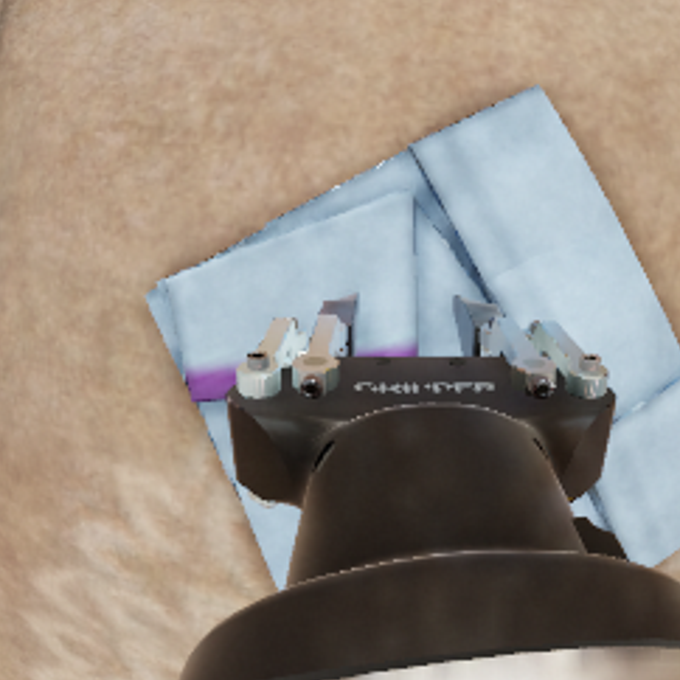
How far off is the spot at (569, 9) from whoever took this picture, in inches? 9.3 inches.
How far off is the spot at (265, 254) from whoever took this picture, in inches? 9.6 inches.
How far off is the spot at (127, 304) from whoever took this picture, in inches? 10.4 inches.
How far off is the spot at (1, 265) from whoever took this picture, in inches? 10.6 inches.
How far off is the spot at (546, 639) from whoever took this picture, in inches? 1.4 inches.
